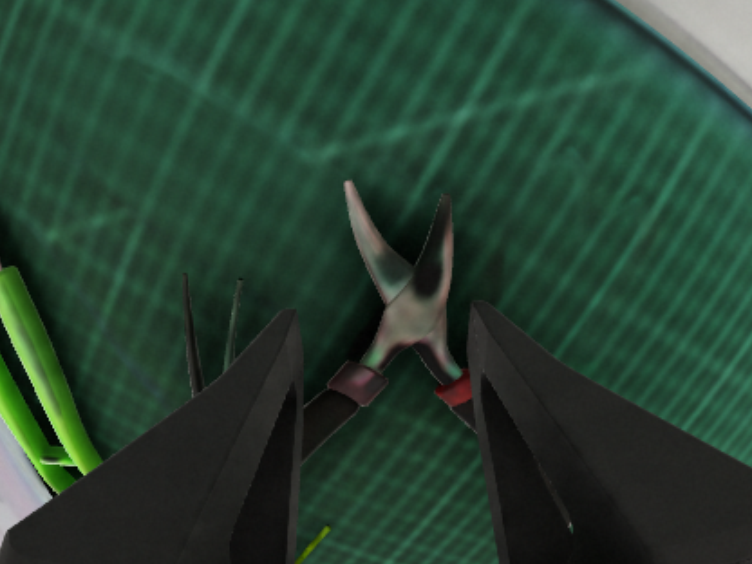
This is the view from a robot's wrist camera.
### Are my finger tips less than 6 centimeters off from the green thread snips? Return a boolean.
False

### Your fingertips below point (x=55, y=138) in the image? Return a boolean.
True.

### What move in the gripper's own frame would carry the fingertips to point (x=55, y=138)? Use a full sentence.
Getting the fingertips onto point (x=55, y=138) requires moving 7.4 centimeters to the left, 3.5 centimeters up and 2.3 centimeters forward.

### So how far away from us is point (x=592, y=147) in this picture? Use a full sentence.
Point (x=592, y=147) sits 11.9 centimeters from the camera.

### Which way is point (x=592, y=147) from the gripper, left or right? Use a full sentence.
The side of the gripper that point (x=592, y=147) is on is the right.

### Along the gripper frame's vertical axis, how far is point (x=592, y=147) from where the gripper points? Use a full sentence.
For the arm to point straight at point (x=592, y=147), its up/down shift in the gripper's own frame is 3.2 centimeters up.

